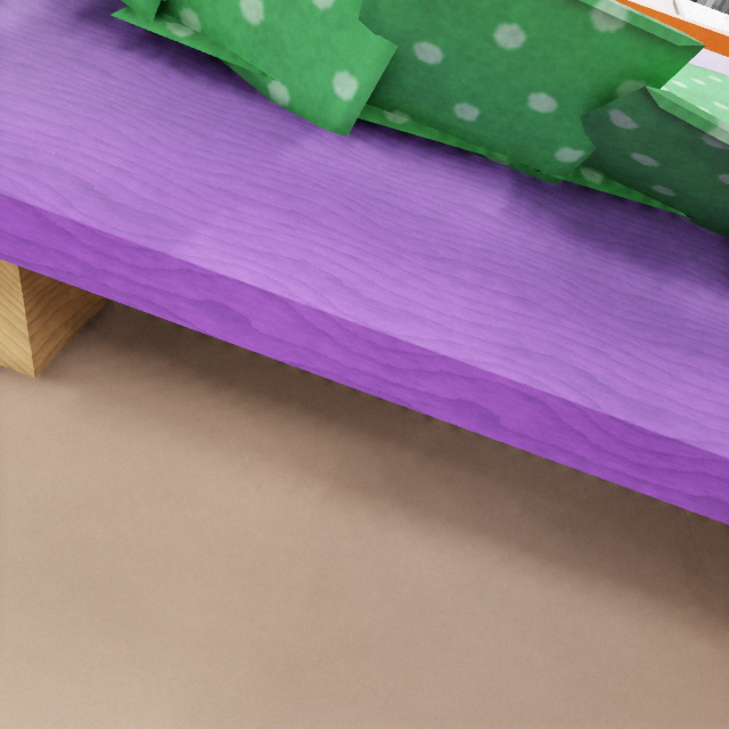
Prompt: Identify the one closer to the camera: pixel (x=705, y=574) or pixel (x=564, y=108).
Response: pixel (x=564, y=108)

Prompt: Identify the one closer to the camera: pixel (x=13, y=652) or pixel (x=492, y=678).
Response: pixel (x=13, y=652)

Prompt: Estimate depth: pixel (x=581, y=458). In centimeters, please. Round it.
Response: 15

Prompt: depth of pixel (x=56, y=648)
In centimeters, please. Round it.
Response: 16

